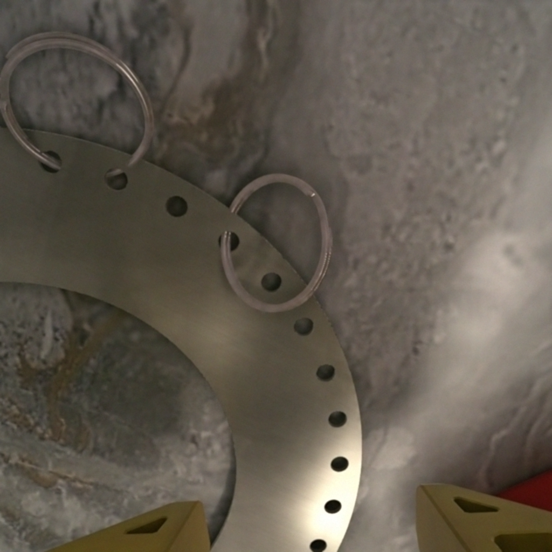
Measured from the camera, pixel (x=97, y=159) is 3.3 inches away.
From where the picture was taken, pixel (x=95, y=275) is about 3.5 inches away.
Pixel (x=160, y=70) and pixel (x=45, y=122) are 0.9 inches apart.
